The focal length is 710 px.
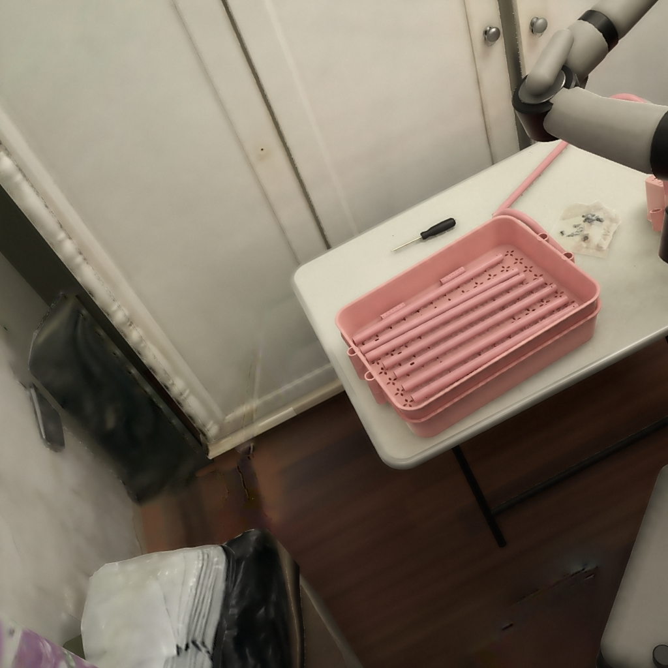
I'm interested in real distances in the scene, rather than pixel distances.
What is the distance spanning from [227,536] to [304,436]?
1.229 feet

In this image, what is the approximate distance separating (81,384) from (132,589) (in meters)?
0.69

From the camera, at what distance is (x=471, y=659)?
5.330ft

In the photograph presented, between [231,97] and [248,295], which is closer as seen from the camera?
[231,97]

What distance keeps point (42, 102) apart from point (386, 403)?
0.87 metres

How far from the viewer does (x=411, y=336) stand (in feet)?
4.34

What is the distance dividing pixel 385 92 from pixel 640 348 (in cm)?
78.6

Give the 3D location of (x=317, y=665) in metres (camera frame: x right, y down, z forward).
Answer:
(-0.034, 0.672, 1.439)

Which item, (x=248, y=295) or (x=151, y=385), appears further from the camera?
(x=151, y=385)

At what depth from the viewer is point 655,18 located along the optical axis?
5.548ft

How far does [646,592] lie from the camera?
142.2 cm

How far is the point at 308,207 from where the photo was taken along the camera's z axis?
170.5 cm

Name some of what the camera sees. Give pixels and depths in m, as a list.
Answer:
- pink rod [439,334]: 1.301 m
- pink tray [531,359]: 1.209 m

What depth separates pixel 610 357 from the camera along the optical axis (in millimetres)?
1221

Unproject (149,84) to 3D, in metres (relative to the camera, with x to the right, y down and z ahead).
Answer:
(-0.364, -0.493, 1.402)

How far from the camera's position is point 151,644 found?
120.1 cm

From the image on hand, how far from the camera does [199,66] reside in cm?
141.3

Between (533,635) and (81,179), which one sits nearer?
(81,179)
